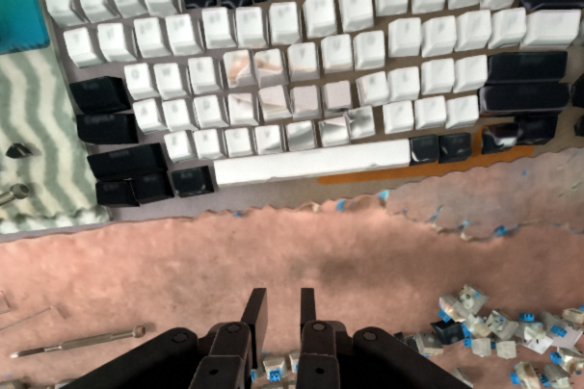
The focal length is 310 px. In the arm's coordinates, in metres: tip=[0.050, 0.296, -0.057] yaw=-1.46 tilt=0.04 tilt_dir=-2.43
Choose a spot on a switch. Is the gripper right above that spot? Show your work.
Switch: pixel (559, 381)
Spot straight below the gripper: (287, 275)
Gap right in the picture ≈ 0.184 m
Gap up in the picture ≈ -0.071 m
Picture right, in the arm's axes = (cos(yaw), sin(yaw)) = (cos(-1.46), sin(-1.46)) = (0.111, -0.994)
Picture up, in the arm's axes = (-sin(yaw), cos(yaw)) = (0.994, 0.111)
Move = gap right · picture right + gap up · picture up = 0.184 · (0.111, -0.994) + (-0.071) · (0.994, 0.111) = (-0.050, -0.191) m
Goal = tip + move = (0.050, 0.296) + (-0.050, -0.191) = (0.000, 0.105) m
Length of the move = √((-0.050)² + (-0.191)²) = 0.197 m
Lined up (within 0.02 m)? 0.197 ≥ 0.02, so no
